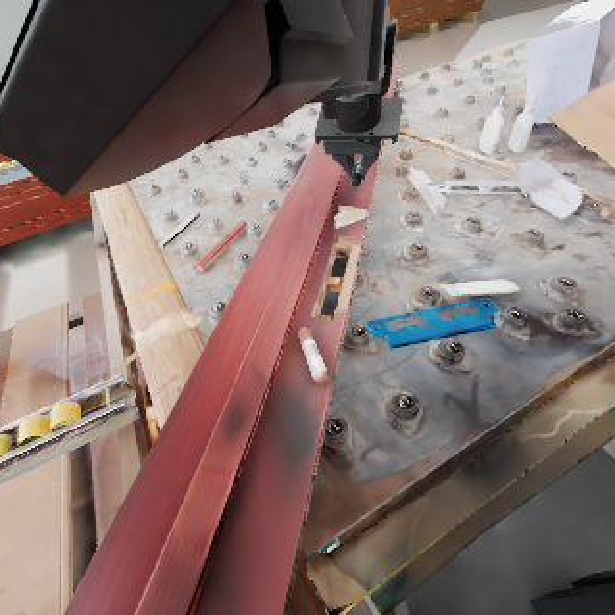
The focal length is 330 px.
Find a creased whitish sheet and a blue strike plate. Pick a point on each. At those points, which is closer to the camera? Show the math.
Creased whitish sheet: pixel (567, 195), depth ~ 47.3 cm
Blue strike plate: pixel (475, 325), depth ~ 35.4 cm
Depths: 35.4 < 47.3
Closer to the camera: blue strike plate
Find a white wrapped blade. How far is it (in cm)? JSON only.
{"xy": [460, 291], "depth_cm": 39.0}
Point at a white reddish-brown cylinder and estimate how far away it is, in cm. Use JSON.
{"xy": [321, 371], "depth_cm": 28.3}
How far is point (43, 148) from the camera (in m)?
0.12
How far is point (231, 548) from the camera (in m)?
0.21
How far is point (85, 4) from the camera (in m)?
0.07
